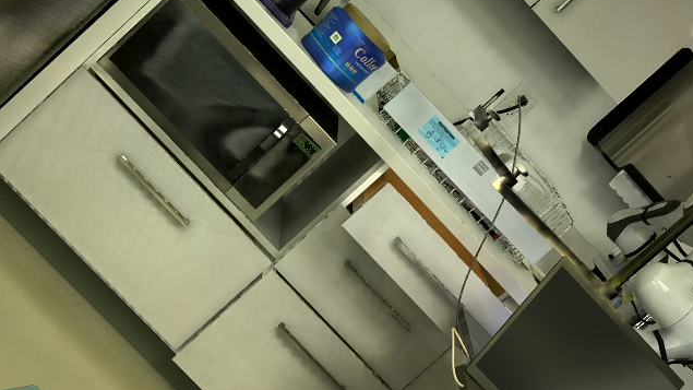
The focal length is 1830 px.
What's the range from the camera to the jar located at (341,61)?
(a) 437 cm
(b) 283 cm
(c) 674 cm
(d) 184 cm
a
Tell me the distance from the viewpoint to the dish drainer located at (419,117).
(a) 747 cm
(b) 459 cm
b
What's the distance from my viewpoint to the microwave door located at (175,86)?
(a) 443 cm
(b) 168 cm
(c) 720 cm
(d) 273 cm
a
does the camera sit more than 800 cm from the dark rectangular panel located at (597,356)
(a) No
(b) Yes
a
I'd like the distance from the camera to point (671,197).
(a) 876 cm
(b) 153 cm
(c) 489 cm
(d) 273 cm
c
